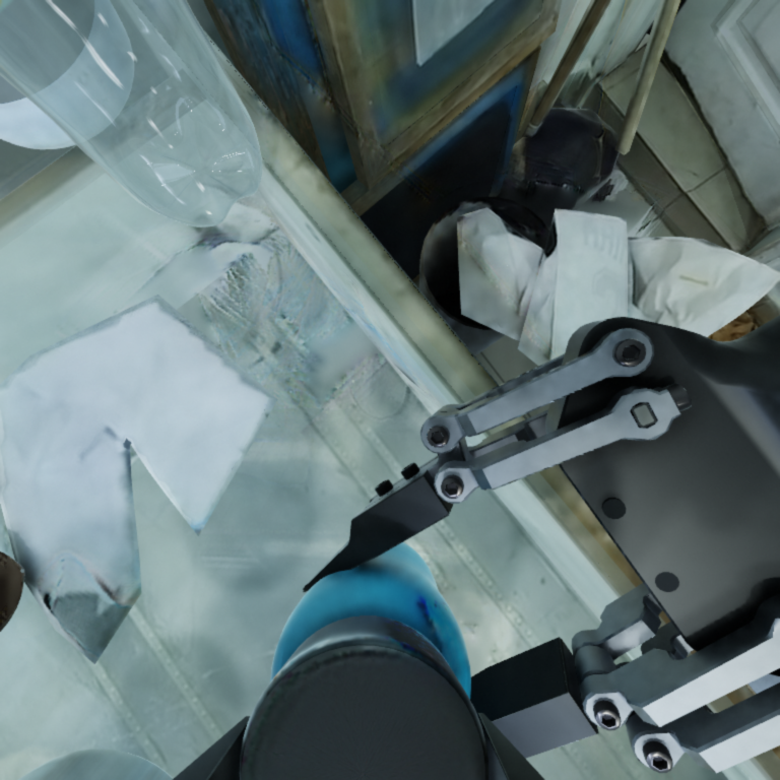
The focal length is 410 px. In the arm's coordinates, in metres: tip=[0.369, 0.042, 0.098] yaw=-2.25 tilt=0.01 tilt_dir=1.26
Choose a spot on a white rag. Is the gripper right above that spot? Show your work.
White rag: at (192, 409)
Going straight down, the gripper lands at: (377, 596)
Gap right in the picture ≈ -0.079 m
Gap up in the picture ≈ 0.077 m
Picture right, in the arm's axes = (cos(yaw), sin(yaw)) = (cos(-2.25), sin(-2.25)) = (-0.628, -0.778)
Picture up, in the arm's axes = (-sin(yaw), cos(yaw)) = (0.778, -0.628)
Move = gap right · picture right + gap up · picture up = -0.079 · (-0.628, -0.778) + 0.077 · (0.778, -0.628) = (0.110, 0.013) m
Goal = tip + move = (0.369, 0.042) + (0.110, 0.013) = (0.479, 0.055) m
Length of the move = √(0.110² + 0.013²) = 0.111 m
Lined up (within 0.02 m)? 0.111 ≥ 0.02, so no
